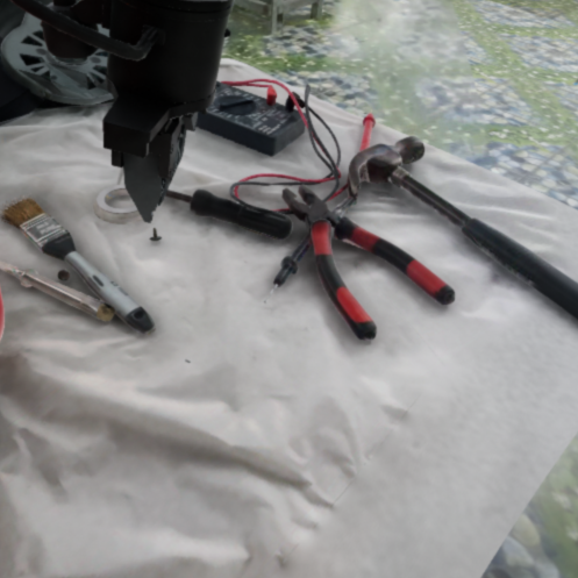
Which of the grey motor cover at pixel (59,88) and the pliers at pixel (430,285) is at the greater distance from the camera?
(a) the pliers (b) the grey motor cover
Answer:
b
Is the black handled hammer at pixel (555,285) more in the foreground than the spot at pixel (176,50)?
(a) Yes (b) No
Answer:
b
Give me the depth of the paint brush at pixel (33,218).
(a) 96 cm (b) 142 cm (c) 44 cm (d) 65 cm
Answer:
c
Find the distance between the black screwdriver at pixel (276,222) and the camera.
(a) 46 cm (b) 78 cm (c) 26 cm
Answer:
a
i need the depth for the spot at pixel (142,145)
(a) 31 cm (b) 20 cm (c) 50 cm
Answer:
a
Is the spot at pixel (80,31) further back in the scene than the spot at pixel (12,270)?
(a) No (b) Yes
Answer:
a
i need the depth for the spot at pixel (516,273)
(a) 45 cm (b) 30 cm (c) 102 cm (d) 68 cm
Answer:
a
